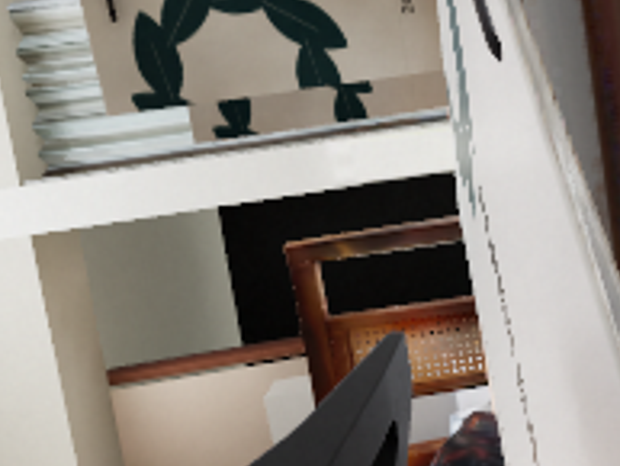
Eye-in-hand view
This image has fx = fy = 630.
Q1. Depth estimate for point (403, 94), please.
A1. 70.0 cm.

Q2. Depth estimate for the flat white paper bag seen at (611, 374), please.
A2. 6.6 cm.

Q3. Depth estimate for point (332, 412), please.
A3. 8.8 cm.

Q4. Depth estimate for point (480, 419), please.
A4. 58.0 cm.

Q5. Depth estimate for point (178, 85), please.
A5. 56.0 cm.

